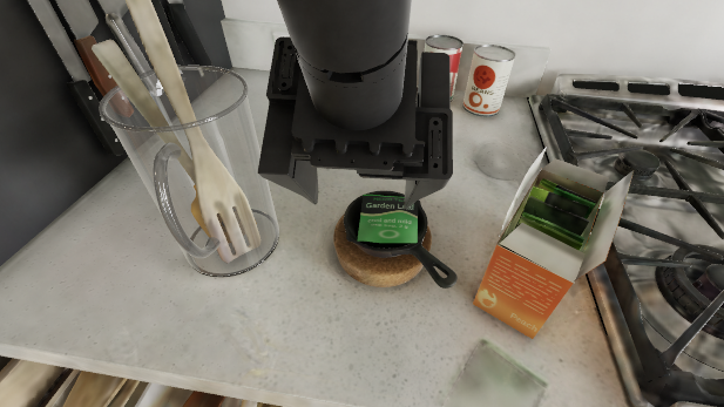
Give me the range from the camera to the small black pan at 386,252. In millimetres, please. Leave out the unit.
367
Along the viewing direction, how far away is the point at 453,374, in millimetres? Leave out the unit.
329
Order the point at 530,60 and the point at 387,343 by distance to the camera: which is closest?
point at 387,343
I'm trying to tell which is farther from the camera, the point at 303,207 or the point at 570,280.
point at 303,207
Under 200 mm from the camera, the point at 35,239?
nope
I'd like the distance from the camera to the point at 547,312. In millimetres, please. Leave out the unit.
314
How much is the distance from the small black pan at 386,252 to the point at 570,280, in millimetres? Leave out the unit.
170
